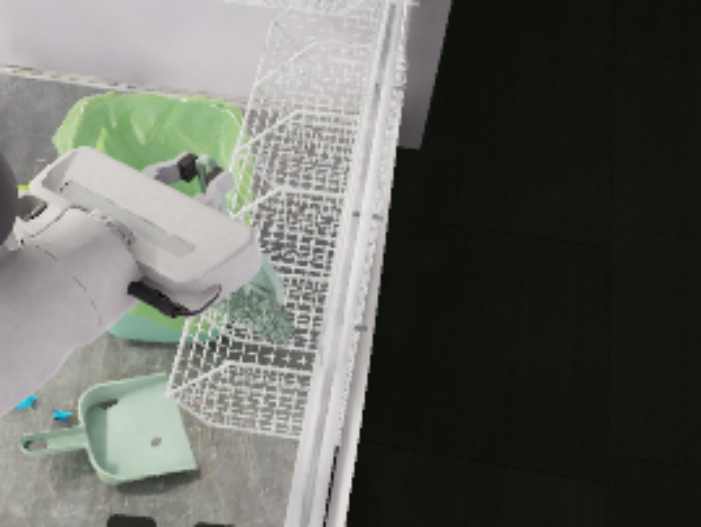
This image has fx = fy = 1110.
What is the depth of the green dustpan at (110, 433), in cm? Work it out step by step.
True span ≈ 20.0 cm
Edge pixels: (21, 450), (180, 420)
Span in pixels = √((180 - 21)² + (450 - 420)²) = 162 px
Depth = focal length × true span / span in pixels = 1110 × 20.0 / 162 = 137.0 cm
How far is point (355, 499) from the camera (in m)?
2.161
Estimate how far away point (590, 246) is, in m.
2.519
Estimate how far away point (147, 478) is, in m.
1.347
